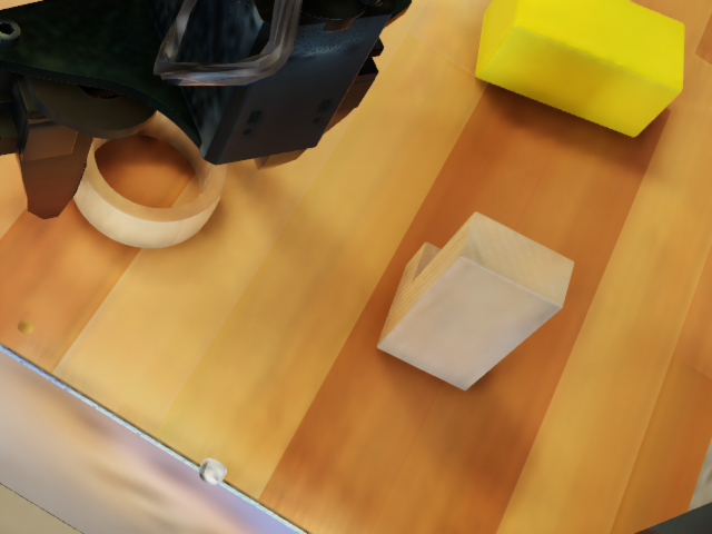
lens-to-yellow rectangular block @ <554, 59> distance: 375 millimetres.
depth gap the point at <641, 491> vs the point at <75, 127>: 89 millimetres.
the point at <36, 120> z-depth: 254 millimetres.
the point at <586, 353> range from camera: 357 millimetres.
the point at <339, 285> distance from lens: 337 millimetres.
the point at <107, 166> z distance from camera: 329 millimetres.
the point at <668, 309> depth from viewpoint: 375 millimetres.
